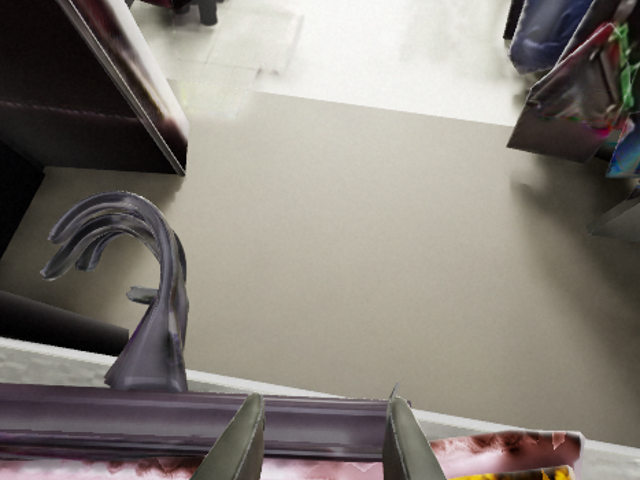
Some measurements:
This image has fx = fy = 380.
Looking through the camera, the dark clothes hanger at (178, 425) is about 0.16 metres away.
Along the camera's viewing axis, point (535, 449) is 0.16 metres out.
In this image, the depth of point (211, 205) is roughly 1.56 metres.
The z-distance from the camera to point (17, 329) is 0.88 metres.
